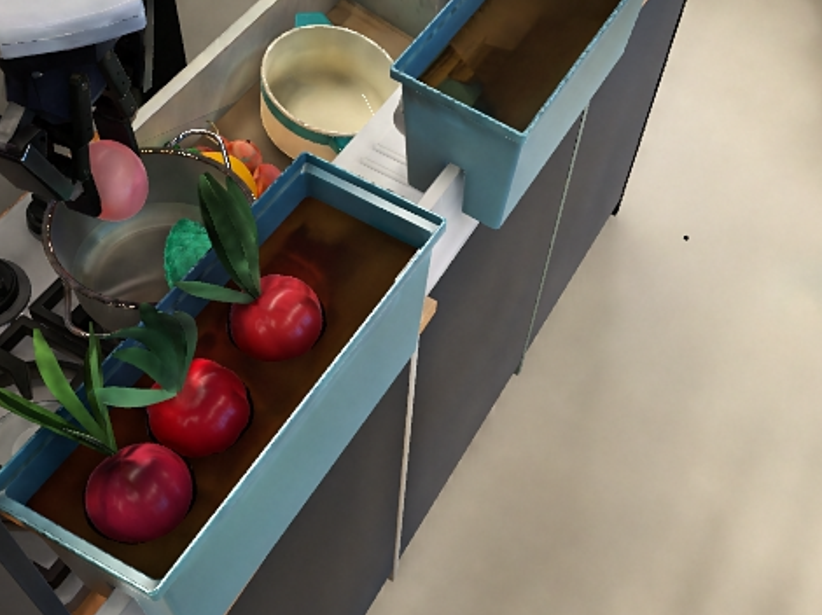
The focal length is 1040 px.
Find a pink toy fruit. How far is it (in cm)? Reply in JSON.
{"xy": [111, 175], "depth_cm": 61.1}
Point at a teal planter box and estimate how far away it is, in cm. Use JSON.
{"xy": [478, 98], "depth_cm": 68.7}
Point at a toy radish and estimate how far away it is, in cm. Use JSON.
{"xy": [119, 505], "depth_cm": 48.0}
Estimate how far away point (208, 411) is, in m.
0.511
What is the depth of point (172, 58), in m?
1.253
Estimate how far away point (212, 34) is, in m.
1.664
